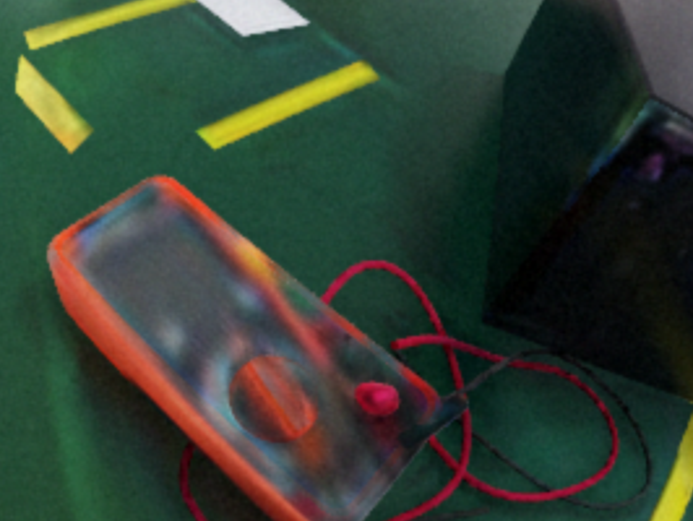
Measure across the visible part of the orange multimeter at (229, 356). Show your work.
Actual span ≈ 8.8 cm
Edges: (169, 421), (299, 282)
Apparent span = √((299 - 169)² + (421 - 282)²) = 190 px
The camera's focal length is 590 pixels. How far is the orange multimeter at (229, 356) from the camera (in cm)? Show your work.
Depth = focal length × actual span / apparent span = 590 × 8.8 / 190 = 27.3 cm
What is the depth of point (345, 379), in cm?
24.5
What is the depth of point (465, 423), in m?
0.280
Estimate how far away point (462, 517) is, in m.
0.264
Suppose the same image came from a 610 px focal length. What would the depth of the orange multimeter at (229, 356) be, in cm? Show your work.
Depth = focal length × actual span / apparent span = 610 × 8.8 / 190 = 28.3 cm
